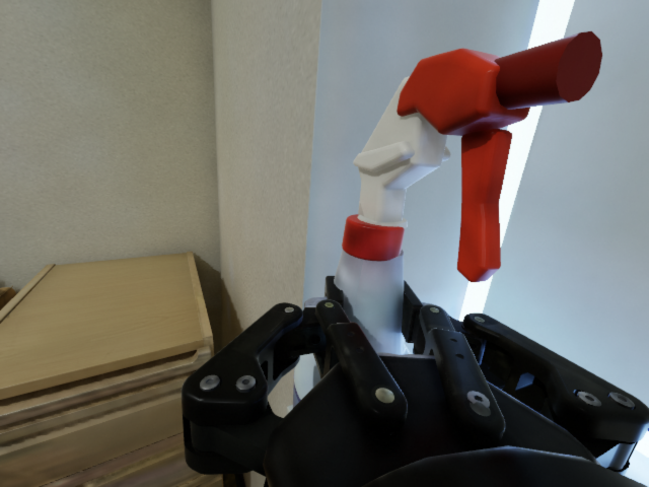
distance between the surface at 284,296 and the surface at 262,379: 30.2 cm
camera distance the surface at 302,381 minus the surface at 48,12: -50.2 cm
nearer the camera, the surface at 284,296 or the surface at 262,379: the surface at 262,379
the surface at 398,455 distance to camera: 6.2 cm
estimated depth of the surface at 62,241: 80.0 cm
